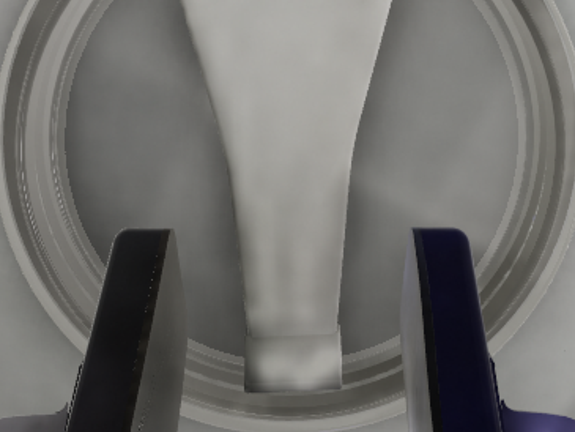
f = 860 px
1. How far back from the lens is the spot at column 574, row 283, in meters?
0.151 meters
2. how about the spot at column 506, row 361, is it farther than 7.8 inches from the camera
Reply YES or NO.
NO
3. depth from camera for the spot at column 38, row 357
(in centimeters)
15.8 centimeters
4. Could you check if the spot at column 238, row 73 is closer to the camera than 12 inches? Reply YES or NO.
YES
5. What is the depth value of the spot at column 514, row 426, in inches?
3.5 inches
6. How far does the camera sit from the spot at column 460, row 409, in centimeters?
8.7 centimeters
